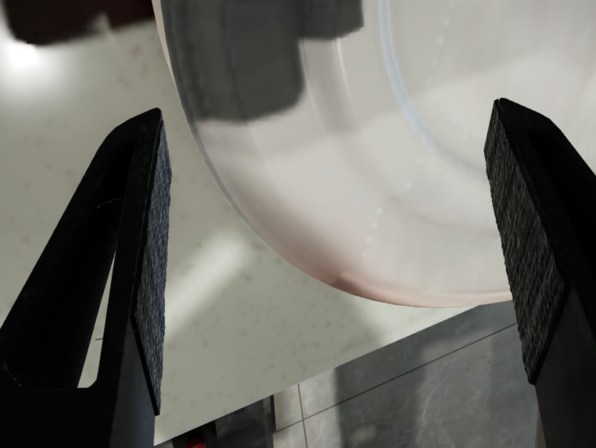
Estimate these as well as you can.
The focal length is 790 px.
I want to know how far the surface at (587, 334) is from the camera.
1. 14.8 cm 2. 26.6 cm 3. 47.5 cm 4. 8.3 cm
4
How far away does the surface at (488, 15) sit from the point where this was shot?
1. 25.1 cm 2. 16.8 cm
2
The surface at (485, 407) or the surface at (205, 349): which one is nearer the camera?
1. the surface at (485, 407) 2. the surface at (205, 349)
2
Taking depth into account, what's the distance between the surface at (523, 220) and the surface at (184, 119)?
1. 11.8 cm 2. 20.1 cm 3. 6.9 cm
1
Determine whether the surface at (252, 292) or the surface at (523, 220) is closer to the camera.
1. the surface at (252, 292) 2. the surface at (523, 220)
2
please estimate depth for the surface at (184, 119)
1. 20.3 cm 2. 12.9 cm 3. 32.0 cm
1
